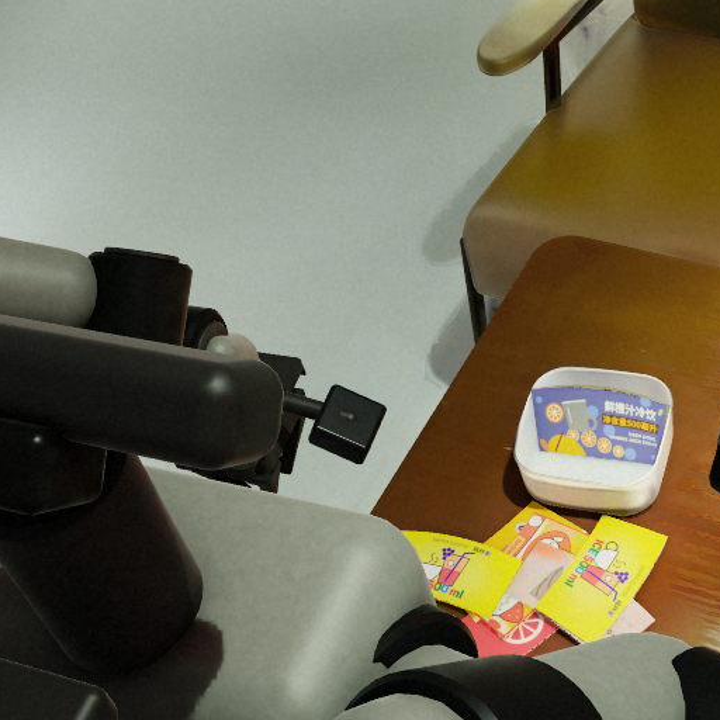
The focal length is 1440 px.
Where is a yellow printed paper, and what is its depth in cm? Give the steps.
Position in the image: (618, 573)
Edges: (576, 554), (634, 597)
Span in pixels = sqrt((634 - 576)^2 + (597 - 554)^2) = 72 px
Actual span: about 6.0 cm
Depth = focal length * actual span / span in pixels = 1440 * 6.0 / 72 = 120.0 cm
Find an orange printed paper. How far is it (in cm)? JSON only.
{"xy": [539, 525], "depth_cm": 122.4}
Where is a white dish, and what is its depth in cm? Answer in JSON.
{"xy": [596, 480], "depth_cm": 124.7}
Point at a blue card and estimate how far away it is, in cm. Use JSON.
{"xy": [608, 428], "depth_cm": 124.6}
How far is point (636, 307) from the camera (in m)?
1.38
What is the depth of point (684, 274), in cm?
139.8
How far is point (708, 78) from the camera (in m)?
1.93
